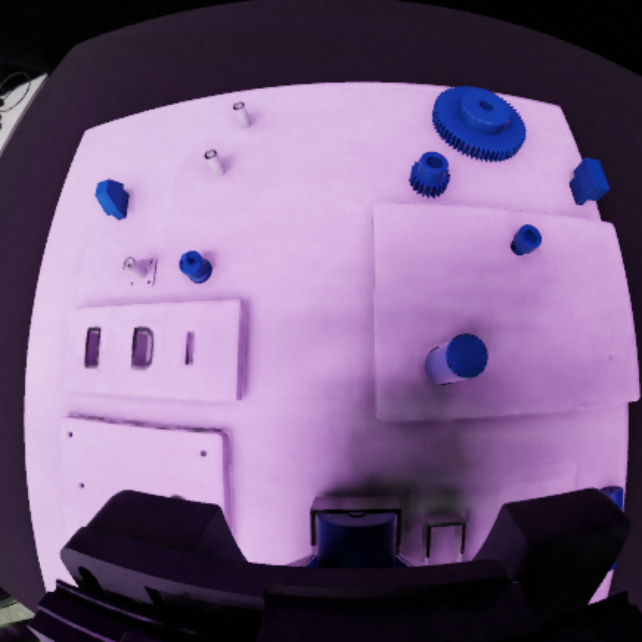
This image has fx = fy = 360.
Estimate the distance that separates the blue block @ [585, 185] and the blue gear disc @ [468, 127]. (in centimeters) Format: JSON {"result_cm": 7.9}
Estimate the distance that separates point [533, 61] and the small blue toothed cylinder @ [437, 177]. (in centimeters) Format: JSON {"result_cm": 20.4}
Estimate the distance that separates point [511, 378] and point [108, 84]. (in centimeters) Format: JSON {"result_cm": 40.6}
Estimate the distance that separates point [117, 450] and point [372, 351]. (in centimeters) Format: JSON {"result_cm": 14.5}
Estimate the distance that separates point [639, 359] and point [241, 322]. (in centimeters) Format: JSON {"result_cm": 23.8}
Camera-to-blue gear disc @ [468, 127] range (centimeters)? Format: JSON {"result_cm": 18.2}
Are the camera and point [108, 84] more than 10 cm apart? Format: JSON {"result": true}
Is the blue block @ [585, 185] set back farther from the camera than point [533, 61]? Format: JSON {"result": false}
